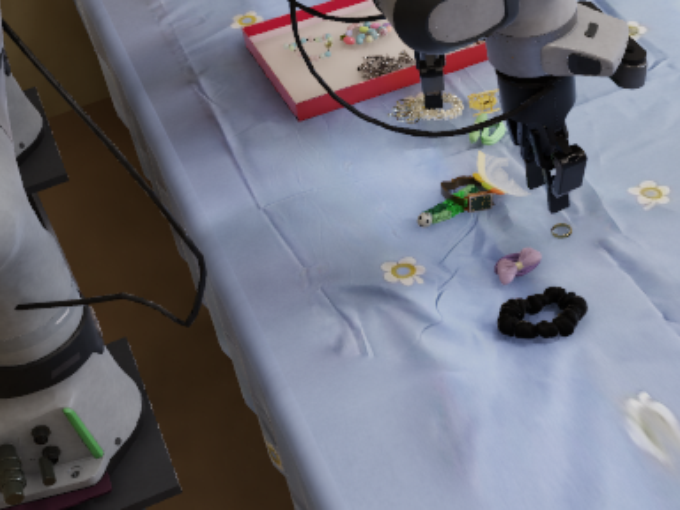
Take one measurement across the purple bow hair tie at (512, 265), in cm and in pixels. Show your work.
Physical size ≈ 5.1 cm
Edges: (498, 274), (539, 251)
Apparent size = √((539 - 498)² + (274 - 251)²) = 47 px
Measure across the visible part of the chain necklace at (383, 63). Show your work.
Physical size ≈ 7.2 cm
Edges: (357, 70), (410, 57)
Apparent size = √((410 - 357)² + (70 - 57)²) = 55 px
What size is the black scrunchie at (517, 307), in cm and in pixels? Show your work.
Physical size ≈ 9.1 cm
Edges: (497, 316), (587, 309)
Apparent size = √((587 - 497)² + (316 - 309)²) = 90 px
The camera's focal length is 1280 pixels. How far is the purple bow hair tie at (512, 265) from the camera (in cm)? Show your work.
Depth = focal length × physical size / apparent size = 1280 × 5.1 / 47 = 138.9 cm
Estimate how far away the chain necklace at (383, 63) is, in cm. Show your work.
Depth = focal length × physical size / apparent size = 1280 × 7.2 / 55 = 167.6 cm
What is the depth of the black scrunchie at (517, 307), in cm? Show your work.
Depth = focal length × physical size / apparent size = 1280 × 9.1 / 90 = 129.4 cm
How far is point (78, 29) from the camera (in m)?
2.60
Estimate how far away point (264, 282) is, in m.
1.39
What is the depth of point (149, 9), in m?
1.86
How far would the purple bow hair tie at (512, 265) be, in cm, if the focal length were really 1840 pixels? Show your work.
Depth = focal length × physical size / apparent size = 1840 × 5.1 / 47 = 199.7 cm
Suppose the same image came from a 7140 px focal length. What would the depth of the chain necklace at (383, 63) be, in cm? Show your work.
Depth = focal length × physical size / apparent size = 7140 × 7.2 / 55 = 934.7 cm
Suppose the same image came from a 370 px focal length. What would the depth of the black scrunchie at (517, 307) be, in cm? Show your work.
Depth = focal length × physical size / apparent size = 370 × 9.1 / 90 = 37.4 cm
